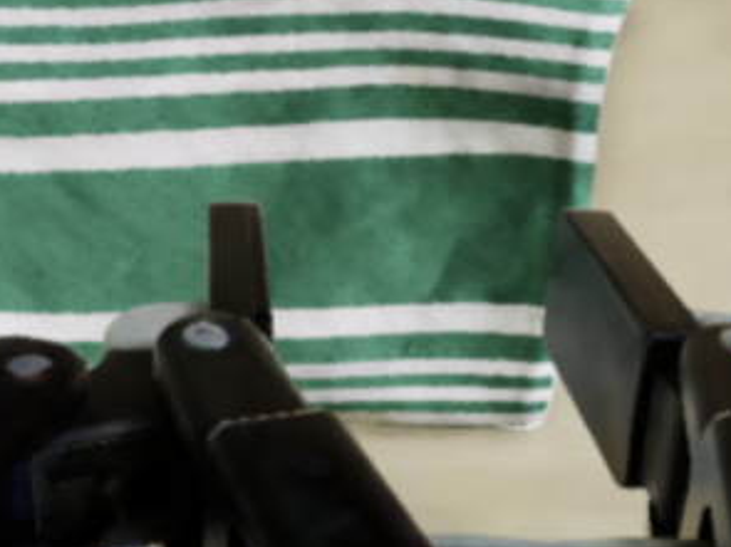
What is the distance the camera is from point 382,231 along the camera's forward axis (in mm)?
367

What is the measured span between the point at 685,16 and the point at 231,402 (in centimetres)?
25.5

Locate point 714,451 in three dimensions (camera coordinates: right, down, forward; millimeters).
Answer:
(30, 15, 109)

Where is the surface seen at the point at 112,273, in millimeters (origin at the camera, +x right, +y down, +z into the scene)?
(-80, 0, 376)

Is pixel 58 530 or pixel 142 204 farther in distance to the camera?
pixel 142 204

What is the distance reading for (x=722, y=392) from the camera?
12.2 cm

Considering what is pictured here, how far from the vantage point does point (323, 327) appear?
0.390 metres

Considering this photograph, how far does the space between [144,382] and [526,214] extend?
0.819 feet

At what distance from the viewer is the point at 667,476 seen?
137 mm

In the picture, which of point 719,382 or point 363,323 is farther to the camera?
point 363,323

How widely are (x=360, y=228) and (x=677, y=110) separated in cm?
9.5

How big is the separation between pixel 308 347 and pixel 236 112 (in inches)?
3.55

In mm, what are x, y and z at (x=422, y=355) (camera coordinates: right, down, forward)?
(18, 26, 398)

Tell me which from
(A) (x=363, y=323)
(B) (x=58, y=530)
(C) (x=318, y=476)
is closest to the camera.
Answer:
(C) (x=318, y=476)

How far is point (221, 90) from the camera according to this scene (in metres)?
0.336

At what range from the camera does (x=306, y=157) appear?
0.351 meters

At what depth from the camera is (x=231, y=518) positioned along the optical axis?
9.9cm

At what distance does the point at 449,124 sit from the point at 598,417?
198 mm

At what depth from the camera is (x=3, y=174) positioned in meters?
0.351

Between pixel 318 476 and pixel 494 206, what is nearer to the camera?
pixel 318 476

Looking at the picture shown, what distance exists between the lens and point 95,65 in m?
0.329

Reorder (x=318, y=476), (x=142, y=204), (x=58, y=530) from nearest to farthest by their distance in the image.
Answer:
(x=318, y=476) → (x=58, y=530) → (x=142, y=204)
